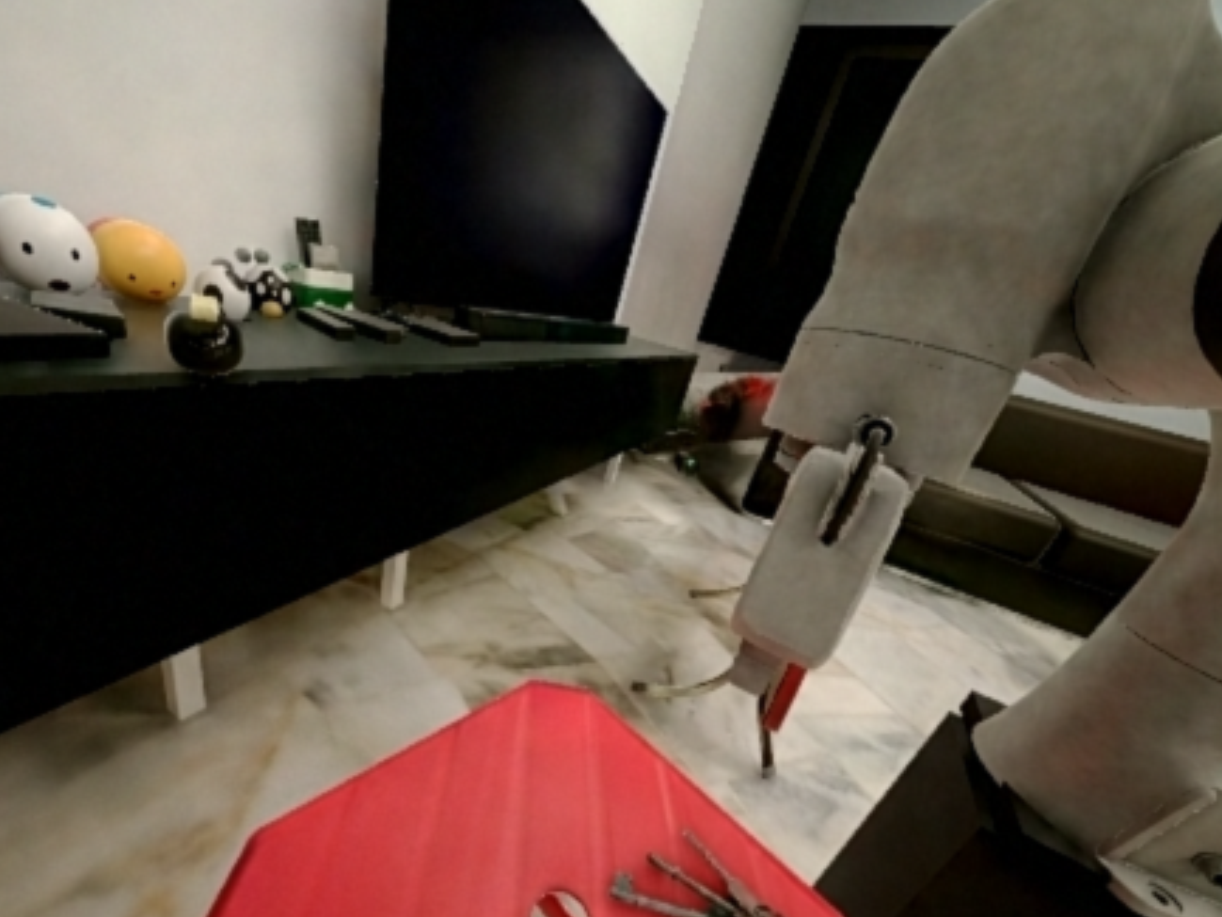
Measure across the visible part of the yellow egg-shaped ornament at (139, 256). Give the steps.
Actual size ≈ 10.0 cm
Endpoints: (121, 293), (153, 229)
Apparent size = √((153 - 121)² + (293 - 229)²) = 72 px
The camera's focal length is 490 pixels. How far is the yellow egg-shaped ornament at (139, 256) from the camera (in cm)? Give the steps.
Depth = focal length · actual size / apparent size = 490 · 10.0 / 72 = 68.1 cm
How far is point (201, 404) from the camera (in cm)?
52.2
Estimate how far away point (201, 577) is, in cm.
59.9
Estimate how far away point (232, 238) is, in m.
0.879
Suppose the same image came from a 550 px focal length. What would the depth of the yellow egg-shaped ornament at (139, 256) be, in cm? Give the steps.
Depth = focal length · actual size / apparent size = 550 · 10.0 / 72 = 76.4 cm
